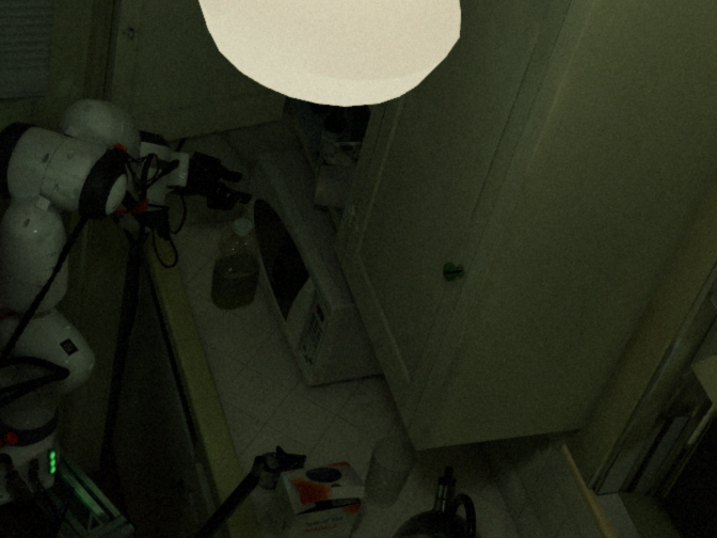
Prompt: What's the range from the camera to the clear drinking glass @ (x=391, y=463), in m? Just the number.
Response: 2.8

Prompt: Estimate the camera's range to the clear bottle @ (x=233, y=295). Use m. Just the number.
Response: 3.0

Prompt: If you measured from the camera, would point (x=289, y=414) or point (x=591, y=293) be closer?
Response: point (x=591, y=293)

Prompt: Looking at this photo, is point (x=671, y=296) farther from the camera than point (x=98, y=40)? Answer yes or no.
Response: no

Prompt: Find the distance between the tea box @ (x=316, y=500) and the camera. Use m. Just the number.
Response: 2.5

